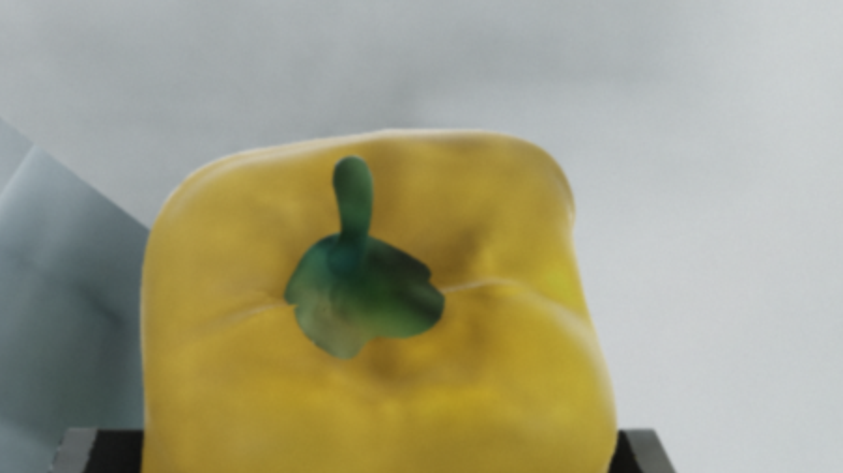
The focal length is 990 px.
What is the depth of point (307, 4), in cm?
25.0
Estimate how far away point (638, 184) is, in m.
0.27
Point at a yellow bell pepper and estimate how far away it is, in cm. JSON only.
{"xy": [365, 359], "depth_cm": 12.6}
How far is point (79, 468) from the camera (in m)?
0.14
